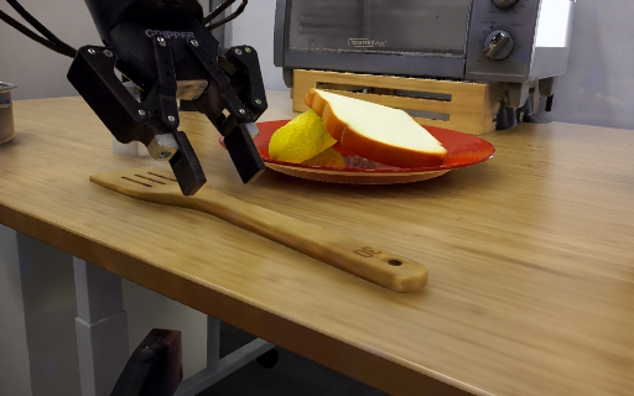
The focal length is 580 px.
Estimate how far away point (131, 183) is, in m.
0.444
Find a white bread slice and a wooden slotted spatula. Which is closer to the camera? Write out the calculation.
White bread slice: pixel (383, 145), depth ≈ 48.2 cm
Wooden slotted spatula: pixel (373, 259), depth ≈ 30.1 cm
Depths: 30.1 < 48.2
Answer: wooden slotted spatula
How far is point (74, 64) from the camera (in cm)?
35.6
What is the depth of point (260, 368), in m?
1.728
